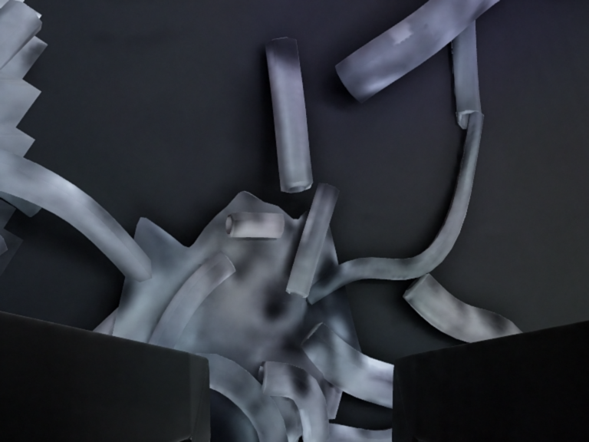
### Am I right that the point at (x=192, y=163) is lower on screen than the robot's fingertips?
No.

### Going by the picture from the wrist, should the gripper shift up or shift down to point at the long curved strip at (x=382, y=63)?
Up.

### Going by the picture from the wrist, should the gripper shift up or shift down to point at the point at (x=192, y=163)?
Up.

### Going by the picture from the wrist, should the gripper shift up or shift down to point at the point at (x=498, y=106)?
Up.

